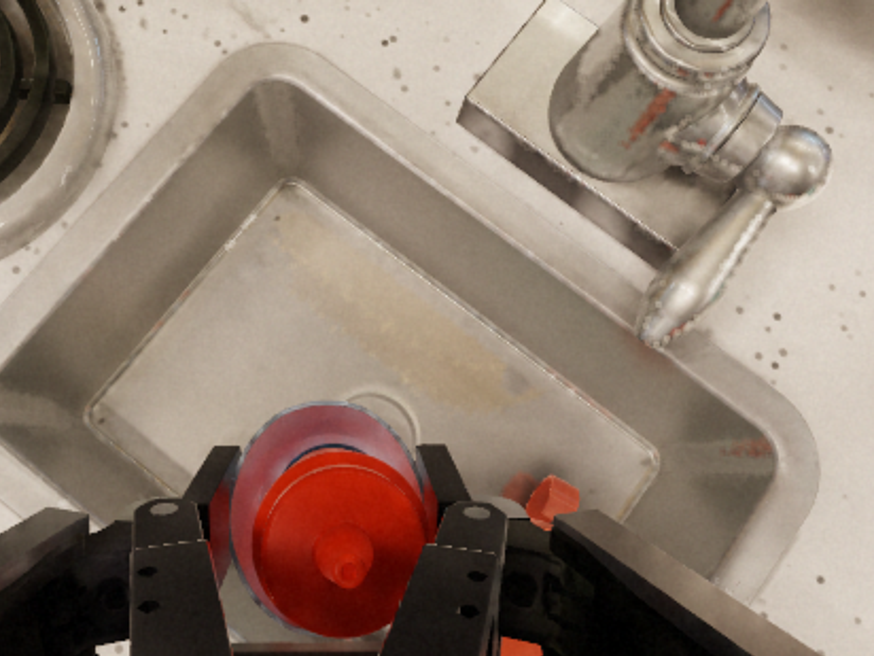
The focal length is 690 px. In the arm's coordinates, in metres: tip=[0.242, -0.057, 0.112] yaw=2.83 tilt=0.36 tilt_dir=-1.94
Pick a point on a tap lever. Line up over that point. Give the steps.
Tap lever: at (690, 285)
Where the gripper would land: (330, 481)
Error right in the image ≈ 0.106 m
Error up in the image ≈ 0.057 m
Image right, in the arm's axes = (cos(yaw), sin(yaw)) = (cos(2.83), sin(2.83)) = (-0.952, 0.307)
Image up, in the arm's axes = (-sin(yaw), cos(yaw)) = (-0.307, -0.952)
Move = error right · image right + error up · image up = 0.106 · (-0.952, 0.307) + 0.057 · (-0.307, -0.952) = (-0.118, -0.022) m
Goal = tip + move = (0.242, -0.057) + (-0.118, -0.022) = (0.124, -0.079) m
Distance to move = √((-0.118)² + (-0.022)²) = 0.120 m
Lined up already (within 0.02 m)? 0.120 ≥ 0.02, so no
